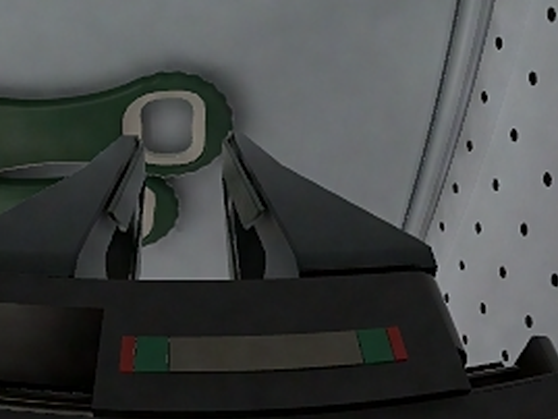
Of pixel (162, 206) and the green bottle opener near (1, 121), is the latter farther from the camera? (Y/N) N
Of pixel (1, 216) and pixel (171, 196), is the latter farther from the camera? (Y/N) Y
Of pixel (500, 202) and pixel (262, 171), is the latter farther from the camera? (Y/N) N
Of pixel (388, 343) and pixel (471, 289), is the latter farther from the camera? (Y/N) Y
